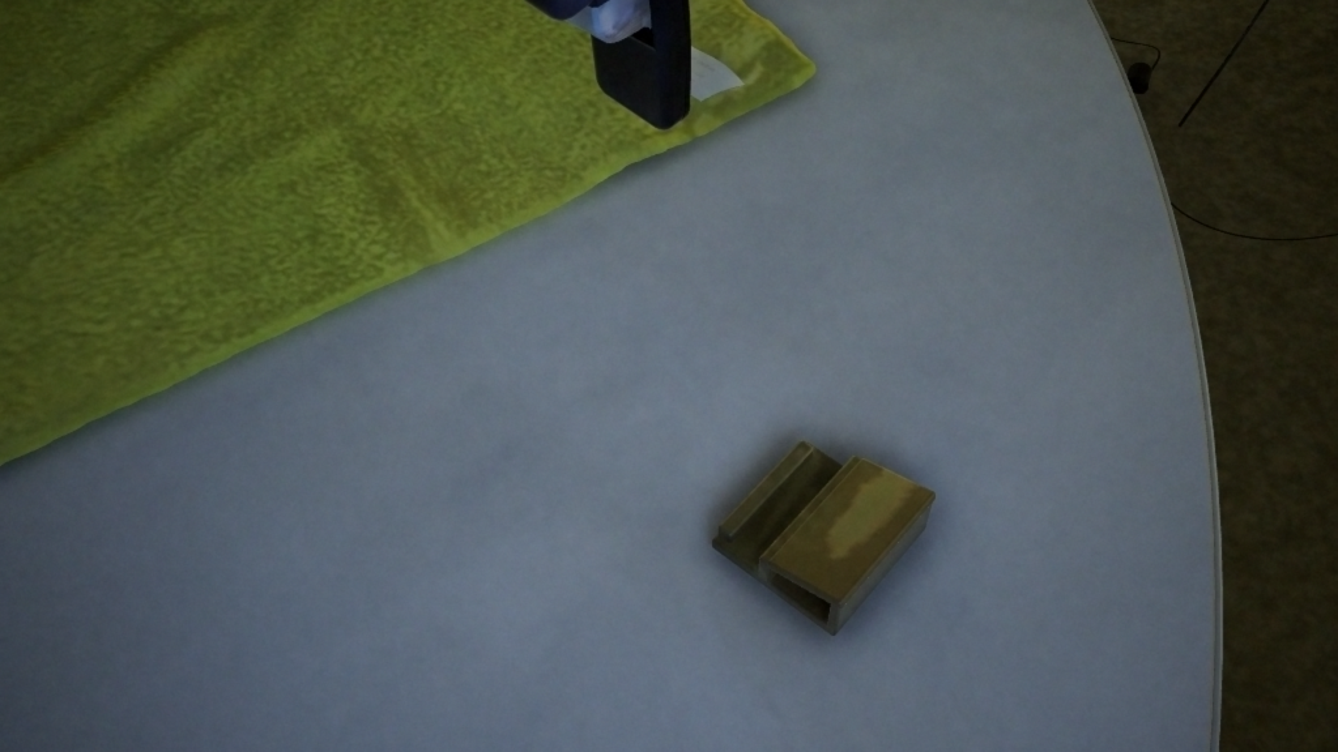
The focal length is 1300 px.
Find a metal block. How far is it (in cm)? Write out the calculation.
Position in the image: (839, 513)
Edges: (774, 592), (871, 461)
Apparent size = sqrt((871 - 774)^2 + (592 - 461)^2) = 163 px
True size: about 4.5 cm
Distance from the camera = focal length * true size / apparent size = 1300 * 4.5 / 163 = 35.9 cm
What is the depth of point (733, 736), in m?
0.33
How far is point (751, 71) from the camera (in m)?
0.47
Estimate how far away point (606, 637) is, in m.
0.34
